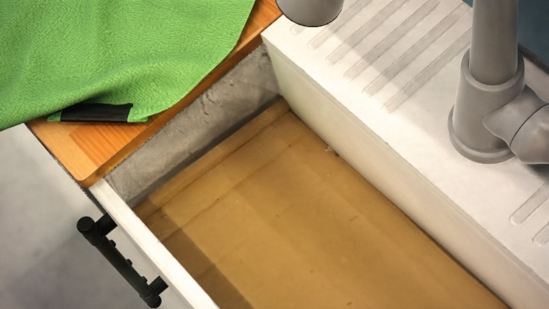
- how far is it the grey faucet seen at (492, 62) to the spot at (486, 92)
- 2.4 cm
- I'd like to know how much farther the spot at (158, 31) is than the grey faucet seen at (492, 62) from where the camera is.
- 16.3 cm
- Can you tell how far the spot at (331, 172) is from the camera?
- 68.7 cm
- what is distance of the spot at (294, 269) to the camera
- 64.2 cm
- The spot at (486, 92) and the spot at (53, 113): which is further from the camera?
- The spot at (53, 113)
